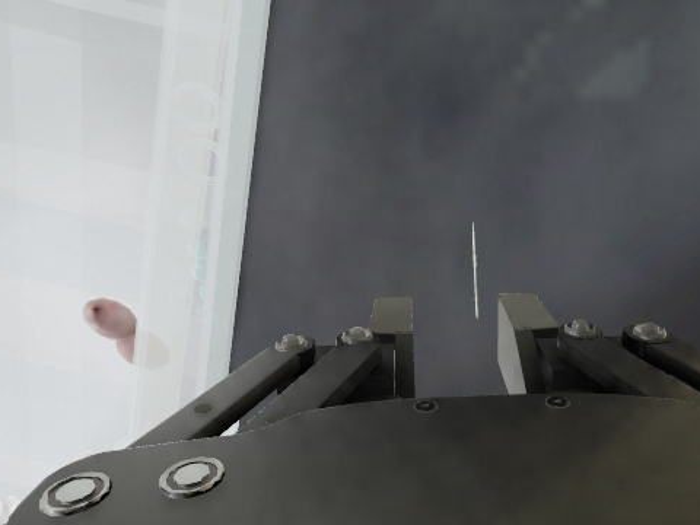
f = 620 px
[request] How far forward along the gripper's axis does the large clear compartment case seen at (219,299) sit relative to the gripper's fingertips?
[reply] Approx. 6.2cm.
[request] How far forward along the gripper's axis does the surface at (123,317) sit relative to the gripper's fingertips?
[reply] Approx. 3.5cm.
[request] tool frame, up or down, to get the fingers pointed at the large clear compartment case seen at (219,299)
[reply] Down.
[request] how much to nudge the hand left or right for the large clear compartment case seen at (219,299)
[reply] Left by 6.8cm.
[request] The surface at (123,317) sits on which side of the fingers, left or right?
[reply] Left.
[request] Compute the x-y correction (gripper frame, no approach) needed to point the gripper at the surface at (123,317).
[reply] Left by 8.5cm; down by 1.1cm.
